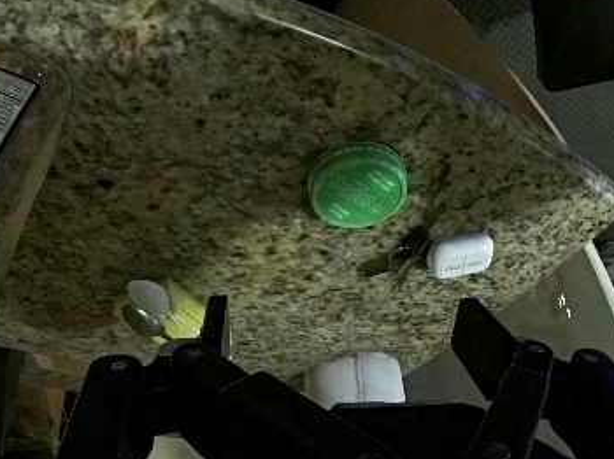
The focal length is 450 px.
- fingertips → pixel (x=165, y=25): 175 mm
- remaining fingertip advance to the green lid located at (x=367, y=179): 139 mm
- move to pixel (x=360, y=91) in tool frame: right 30 mm, up 86 mm, forward 120 mm
- forward gap from the gripper tips along the approach axis to the keys located at (x=418, y=235): 182 mm
